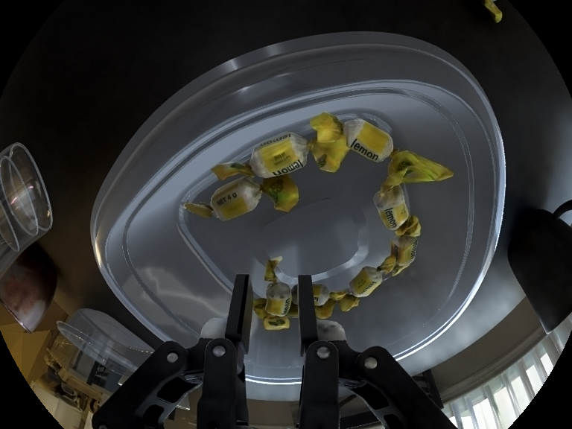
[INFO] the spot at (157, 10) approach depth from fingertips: 0.023 meters
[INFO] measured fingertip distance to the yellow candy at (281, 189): 0.052 meters
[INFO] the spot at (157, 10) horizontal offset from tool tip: left: 0.054 meters
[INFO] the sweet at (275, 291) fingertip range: 0.019 meters
